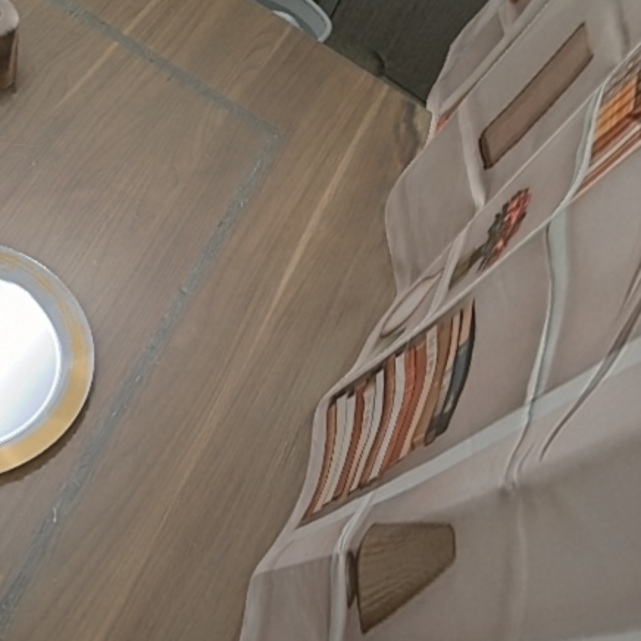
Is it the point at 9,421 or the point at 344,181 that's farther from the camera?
point at 344,181
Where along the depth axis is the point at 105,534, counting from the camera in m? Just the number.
0.698
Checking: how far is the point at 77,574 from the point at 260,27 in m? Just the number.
0.814
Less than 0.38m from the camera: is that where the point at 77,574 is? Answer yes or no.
no
